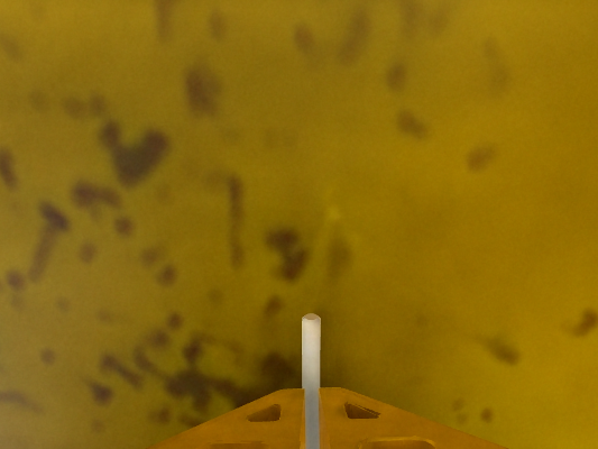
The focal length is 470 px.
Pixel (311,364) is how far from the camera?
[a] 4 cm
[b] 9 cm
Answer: b
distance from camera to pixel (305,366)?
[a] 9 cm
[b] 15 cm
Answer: a
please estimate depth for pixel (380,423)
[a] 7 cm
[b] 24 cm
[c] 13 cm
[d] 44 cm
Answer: a
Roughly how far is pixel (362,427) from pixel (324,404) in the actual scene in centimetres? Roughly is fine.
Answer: 1 cm.
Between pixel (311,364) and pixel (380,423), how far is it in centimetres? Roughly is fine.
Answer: 2 cm.
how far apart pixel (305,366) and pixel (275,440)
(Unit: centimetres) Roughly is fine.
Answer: 2 cm.
